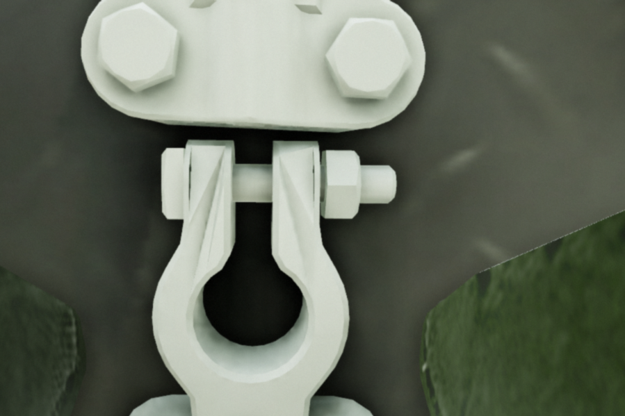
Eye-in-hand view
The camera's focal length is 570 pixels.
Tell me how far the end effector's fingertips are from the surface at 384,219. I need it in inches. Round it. approx. 1 inch
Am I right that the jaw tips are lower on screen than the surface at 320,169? yes
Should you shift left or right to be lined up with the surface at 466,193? right
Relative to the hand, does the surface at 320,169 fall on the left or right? right
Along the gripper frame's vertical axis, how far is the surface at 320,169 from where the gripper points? 14 mm up
